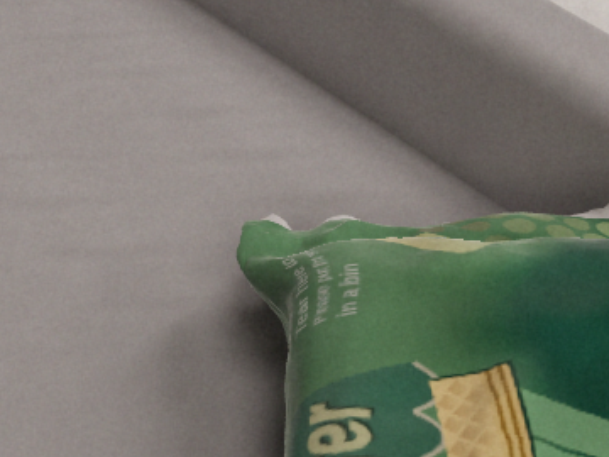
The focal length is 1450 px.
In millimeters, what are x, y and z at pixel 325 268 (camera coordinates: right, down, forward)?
(2, 4, 138)

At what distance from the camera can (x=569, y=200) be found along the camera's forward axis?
16.9 cm

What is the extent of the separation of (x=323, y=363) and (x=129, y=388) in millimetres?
39

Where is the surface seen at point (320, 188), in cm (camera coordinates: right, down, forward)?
(0.2, -0.5, 18.1)

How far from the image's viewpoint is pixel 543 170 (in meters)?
0.171

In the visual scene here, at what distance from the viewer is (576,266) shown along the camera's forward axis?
0.438 feet

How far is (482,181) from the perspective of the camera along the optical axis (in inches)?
6.97

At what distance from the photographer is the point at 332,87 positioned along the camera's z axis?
0.192 m

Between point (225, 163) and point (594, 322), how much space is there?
7.0 cm

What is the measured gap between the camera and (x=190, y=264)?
0.174m

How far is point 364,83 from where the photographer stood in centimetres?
18.8

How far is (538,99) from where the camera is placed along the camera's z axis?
0.170 metres

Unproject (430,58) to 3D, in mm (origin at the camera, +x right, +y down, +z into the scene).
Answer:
(16, -21, 180)

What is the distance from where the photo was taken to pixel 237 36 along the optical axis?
20.2 cm

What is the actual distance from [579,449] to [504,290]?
1.9 centimetres
